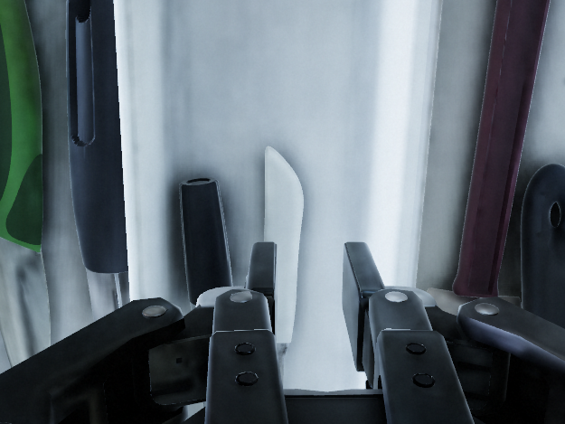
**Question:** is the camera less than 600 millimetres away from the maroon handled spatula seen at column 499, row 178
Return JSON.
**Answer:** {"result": true}

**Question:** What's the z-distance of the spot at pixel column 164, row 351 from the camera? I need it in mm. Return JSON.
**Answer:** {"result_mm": 121}

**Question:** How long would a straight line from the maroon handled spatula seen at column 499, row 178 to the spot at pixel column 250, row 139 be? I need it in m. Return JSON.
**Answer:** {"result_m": 0.102}

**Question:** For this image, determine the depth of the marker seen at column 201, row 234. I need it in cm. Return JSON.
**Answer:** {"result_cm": 23.3}

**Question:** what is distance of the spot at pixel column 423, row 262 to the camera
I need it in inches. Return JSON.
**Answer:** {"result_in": 10.1}

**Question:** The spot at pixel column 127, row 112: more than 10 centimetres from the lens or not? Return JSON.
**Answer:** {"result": true}

